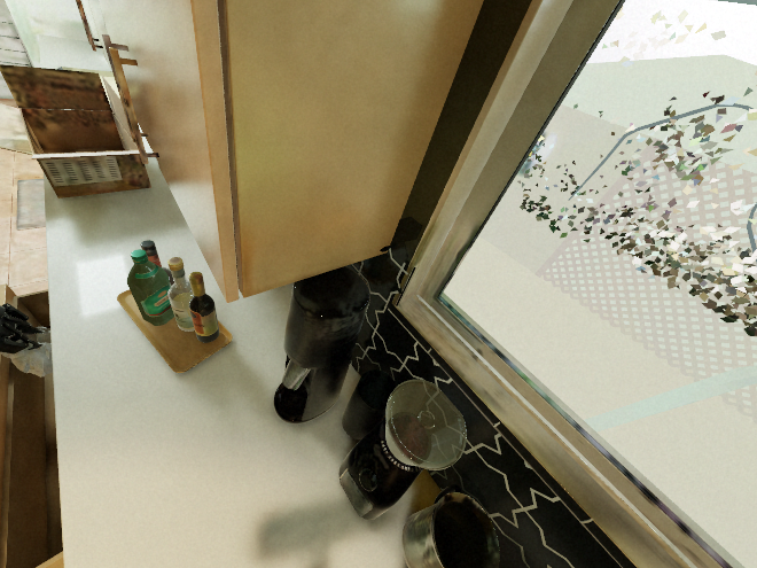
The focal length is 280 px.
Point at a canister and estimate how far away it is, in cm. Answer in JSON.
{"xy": [452, 551], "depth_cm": 57.7}
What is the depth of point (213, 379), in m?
0.738
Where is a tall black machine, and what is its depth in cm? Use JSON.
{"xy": [329, 329], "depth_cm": 46.3}
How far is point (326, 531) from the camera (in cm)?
57.3
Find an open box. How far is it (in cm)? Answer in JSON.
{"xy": [76, 165], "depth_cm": 106.5}
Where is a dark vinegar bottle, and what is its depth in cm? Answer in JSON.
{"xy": [202, 324], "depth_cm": 73.9}
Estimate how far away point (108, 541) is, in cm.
49.9
